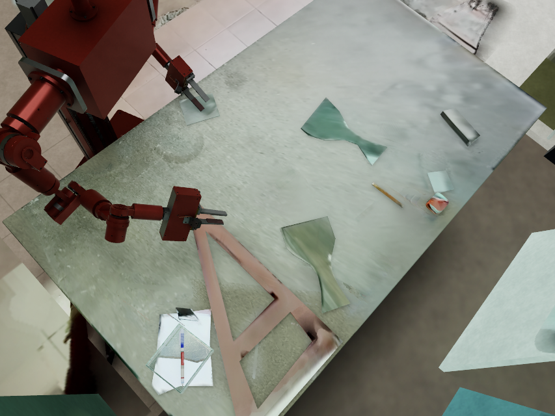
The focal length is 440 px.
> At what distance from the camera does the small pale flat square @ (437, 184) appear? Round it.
Roughly 1.7 m.
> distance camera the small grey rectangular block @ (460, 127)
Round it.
Estimated at 1.8 m.
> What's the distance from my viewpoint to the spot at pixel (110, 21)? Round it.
Close to 1.1 m.
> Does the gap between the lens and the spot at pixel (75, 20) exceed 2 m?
No.
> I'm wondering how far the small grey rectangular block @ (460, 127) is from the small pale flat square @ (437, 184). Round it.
About 0.3 m, straight-line.
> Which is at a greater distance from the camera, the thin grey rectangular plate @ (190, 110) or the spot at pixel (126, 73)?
That's the thin grey rectangular plate @ (190, 110).
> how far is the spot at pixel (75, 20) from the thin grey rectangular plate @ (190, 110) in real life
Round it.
Estimated: 0.6 m.
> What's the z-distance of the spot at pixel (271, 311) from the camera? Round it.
Roughly 1.4 m from the viewpoint.
